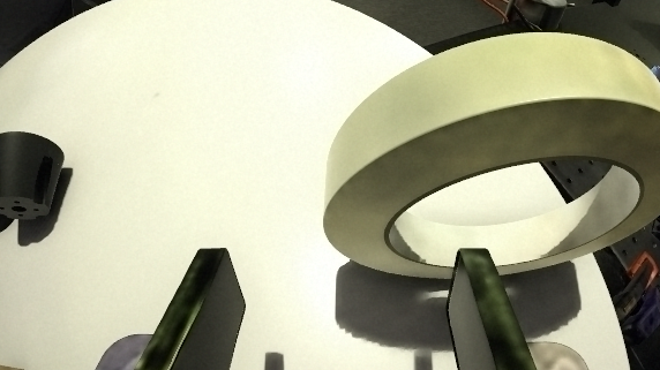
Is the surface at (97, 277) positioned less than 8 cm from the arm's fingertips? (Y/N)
N
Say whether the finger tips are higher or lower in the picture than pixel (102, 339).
Higher
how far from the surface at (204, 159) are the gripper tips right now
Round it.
~13 cm
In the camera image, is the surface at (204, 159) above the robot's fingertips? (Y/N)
Y
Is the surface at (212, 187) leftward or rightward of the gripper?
Left
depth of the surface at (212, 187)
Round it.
~16 cm
